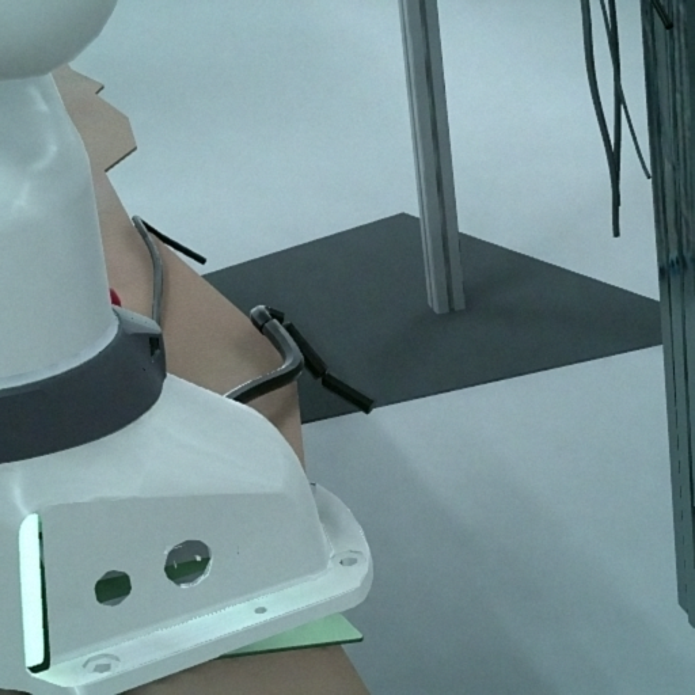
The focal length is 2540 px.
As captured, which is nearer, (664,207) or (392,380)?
(664,207)

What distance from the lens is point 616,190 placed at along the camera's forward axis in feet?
7.788

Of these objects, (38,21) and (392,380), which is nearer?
(38,21)

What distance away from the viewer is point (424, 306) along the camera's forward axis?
3378 mm

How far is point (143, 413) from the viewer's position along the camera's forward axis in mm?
1144

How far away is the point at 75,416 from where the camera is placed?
111.8 cm

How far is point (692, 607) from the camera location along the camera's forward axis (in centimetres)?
255.7

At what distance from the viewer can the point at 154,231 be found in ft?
5.525

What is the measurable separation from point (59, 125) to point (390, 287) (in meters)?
2.326

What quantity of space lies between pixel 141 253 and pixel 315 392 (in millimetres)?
1547

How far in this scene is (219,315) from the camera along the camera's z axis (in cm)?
151.9

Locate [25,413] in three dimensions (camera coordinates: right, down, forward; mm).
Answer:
(-140, 29, 1107)

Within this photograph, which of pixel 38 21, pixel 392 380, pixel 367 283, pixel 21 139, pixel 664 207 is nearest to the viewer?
pixel 38 21

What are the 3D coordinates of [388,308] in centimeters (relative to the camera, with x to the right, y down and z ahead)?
(5.5, -5.1, 338.2)

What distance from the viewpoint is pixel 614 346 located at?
10.492 ft

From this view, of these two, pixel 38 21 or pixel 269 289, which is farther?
pixel 269 289

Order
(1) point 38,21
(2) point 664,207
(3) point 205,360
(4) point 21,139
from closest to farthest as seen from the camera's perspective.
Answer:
1. (1) point 38,21
2. (4) point 21,139
3. (3) point 205,360
4. (2) point 664,207

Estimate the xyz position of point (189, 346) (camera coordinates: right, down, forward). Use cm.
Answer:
(-9.2, 0.0, 148.1)

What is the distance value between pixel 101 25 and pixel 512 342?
7.373ft

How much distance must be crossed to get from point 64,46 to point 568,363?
86.68 inches

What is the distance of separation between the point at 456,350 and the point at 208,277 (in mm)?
468

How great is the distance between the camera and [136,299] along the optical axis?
155.5 centimetres

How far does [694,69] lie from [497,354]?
96.9cm
